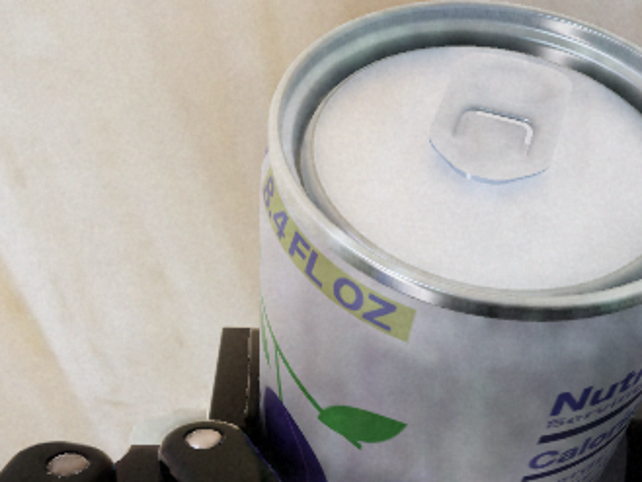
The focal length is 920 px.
A string stretched from the can at (488, 213) to pixel (188, 428) would measure 5.1 centimeters.
The camera's distance to pixel (49, 0) comes out to 15.5 centimeters.
From pixel (627, 53) to pixel (235, 239) it is 10.3 centimeters.
Of pixel (141, 114) and the can at (488, 213), the more remote from the camera is pixel (141, 114).
